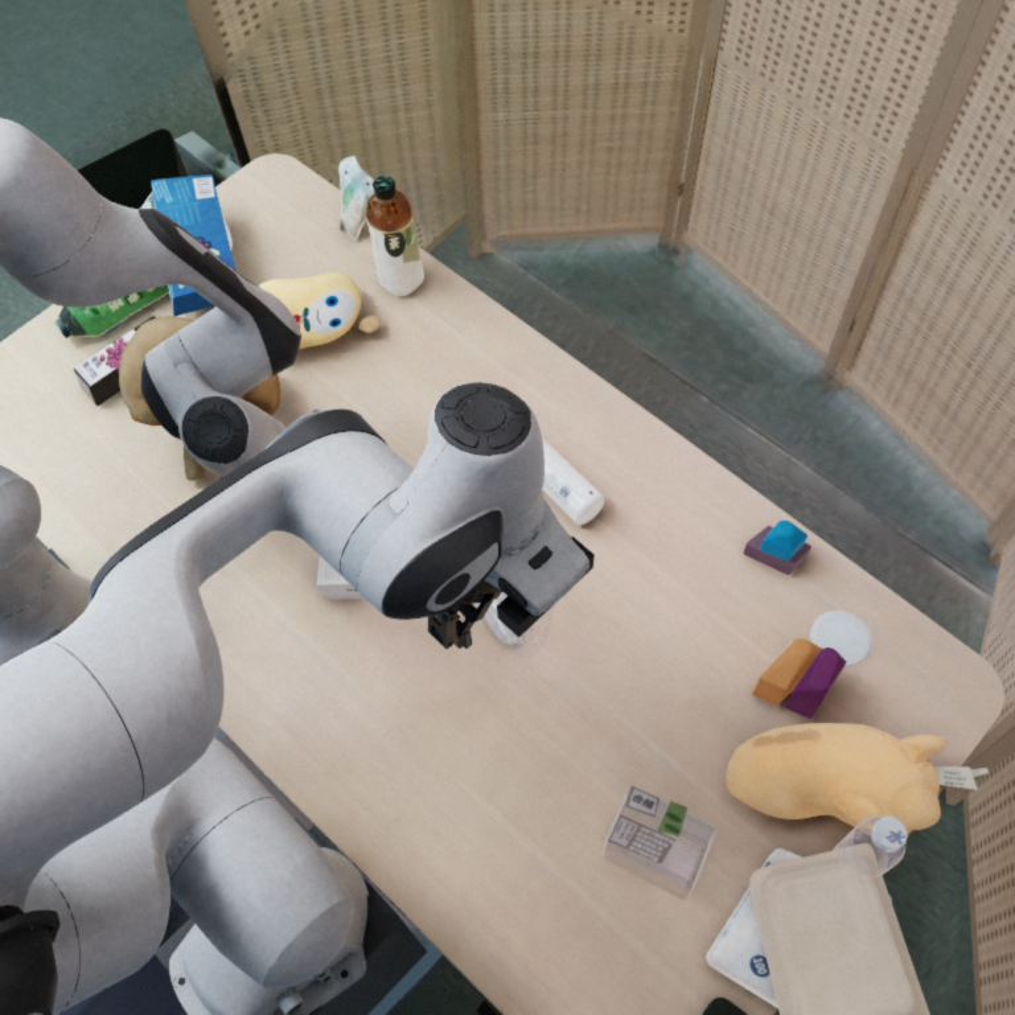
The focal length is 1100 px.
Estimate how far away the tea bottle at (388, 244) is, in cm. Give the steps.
Actual span: about 6.5 cm
Edge pixels: (372, 248), (417, 239)
Apparent span = sqrt((417 - 372)^2 + (248 - 239)^2) = 46 px
Distance = focal length * actual span / apparent span = 1100 * 6.5 / 46 = 155.4 cm
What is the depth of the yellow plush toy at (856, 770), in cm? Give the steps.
Actual span: about 11.3 cm
Edge pixels: (850, 824), (862, 724)
Apparent span = sqrt((862 - 850)^2 + (824 - 724)^2) = 101 px
Distance = focal length * actual span / apparent span = 1100 * 11.3 / 101 = 123.1 cm
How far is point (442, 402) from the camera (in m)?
0.785
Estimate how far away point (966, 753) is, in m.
1.284
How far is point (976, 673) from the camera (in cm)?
133.0
